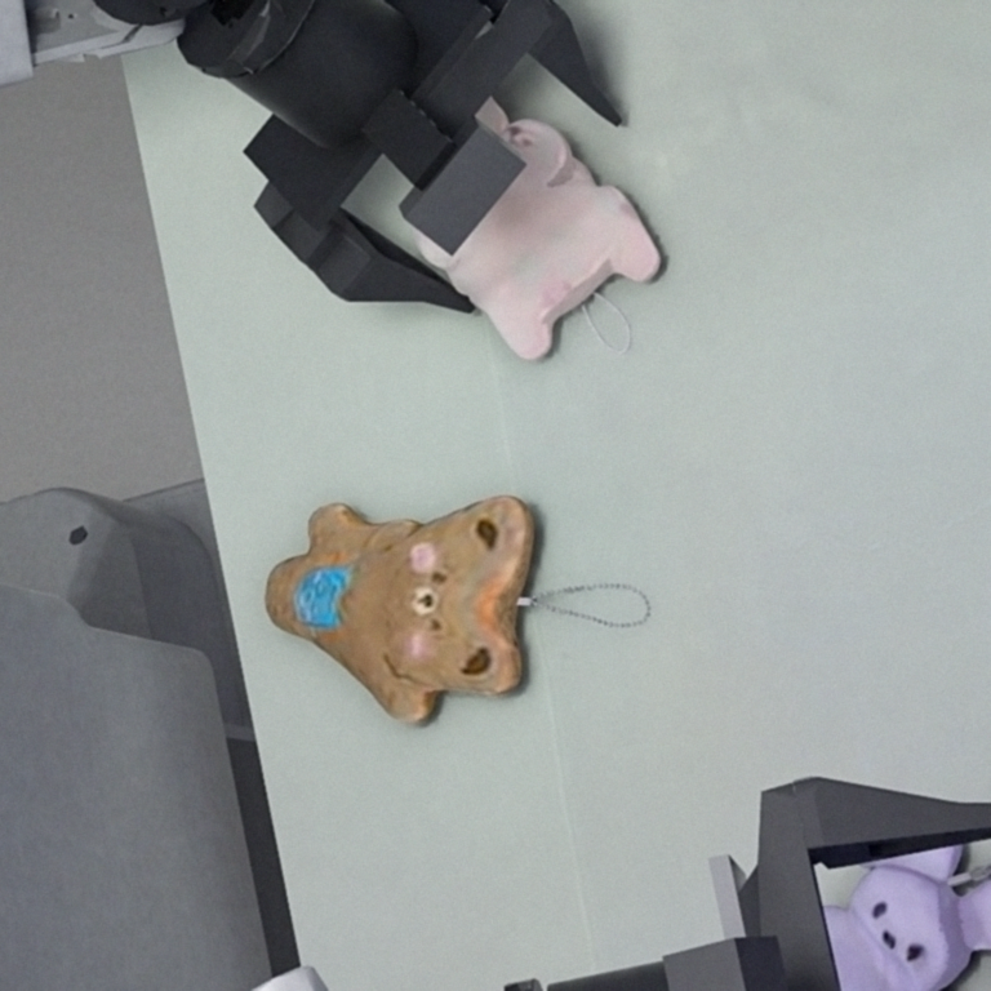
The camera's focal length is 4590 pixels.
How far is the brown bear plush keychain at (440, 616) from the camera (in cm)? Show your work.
Actual size ~ 9.4 cm
Edges: (376, 701), (526, 505)
Size in pixels = sqrt((526 - 376)**2 + (701 - 505)**2) = 247 px
Distance from the camera = focal length * actual size / size in pixels = 4590 * 9.4 / 247 = 174.7 cm
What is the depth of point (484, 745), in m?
1.749
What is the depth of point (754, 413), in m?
1.726
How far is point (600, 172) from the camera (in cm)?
175.9
